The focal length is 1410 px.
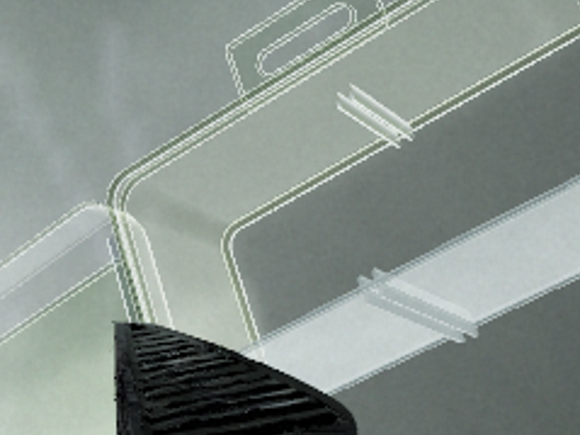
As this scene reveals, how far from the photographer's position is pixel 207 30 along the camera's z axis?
0.39m

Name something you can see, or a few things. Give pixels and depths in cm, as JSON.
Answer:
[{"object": "clear long divider", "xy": [503, 273], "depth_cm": 30.3}]

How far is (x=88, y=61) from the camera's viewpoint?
40.8 cm

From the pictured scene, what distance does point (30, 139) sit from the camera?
41.3 centimetres

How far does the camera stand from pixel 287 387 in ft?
0.58

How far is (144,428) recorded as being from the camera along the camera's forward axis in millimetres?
163

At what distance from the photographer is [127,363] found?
183mm

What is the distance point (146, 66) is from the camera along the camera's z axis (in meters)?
0.40
